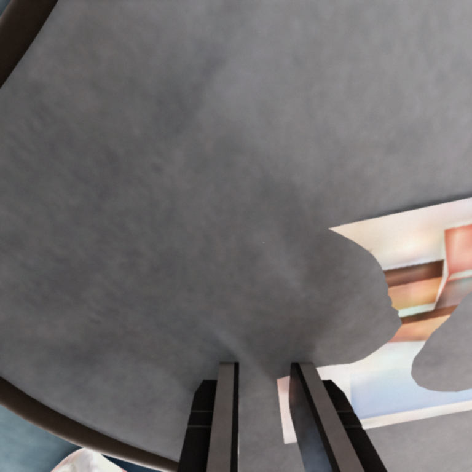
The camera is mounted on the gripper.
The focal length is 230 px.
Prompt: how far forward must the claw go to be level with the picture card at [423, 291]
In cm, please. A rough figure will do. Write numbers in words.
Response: One centimetre

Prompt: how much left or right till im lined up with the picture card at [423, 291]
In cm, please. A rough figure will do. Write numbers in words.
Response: Five centimetres right

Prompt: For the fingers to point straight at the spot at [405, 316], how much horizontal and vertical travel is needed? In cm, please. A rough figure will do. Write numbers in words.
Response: Five centimetres right, then two centimetres up

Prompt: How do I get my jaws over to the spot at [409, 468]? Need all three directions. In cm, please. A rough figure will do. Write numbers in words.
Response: Seven centimetres right, then six centimetres down, then two centimetres forward

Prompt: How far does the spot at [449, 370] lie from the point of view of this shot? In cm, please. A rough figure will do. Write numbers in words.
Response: Nine centimetres

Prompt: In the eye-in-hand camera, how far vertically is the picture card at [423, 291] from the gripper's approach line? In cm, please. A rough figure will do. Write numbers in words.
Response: Three centimetres up

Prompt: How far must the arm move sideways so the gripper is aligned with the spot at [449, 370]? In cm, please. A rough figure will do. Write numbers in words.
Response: Seven centimetres right

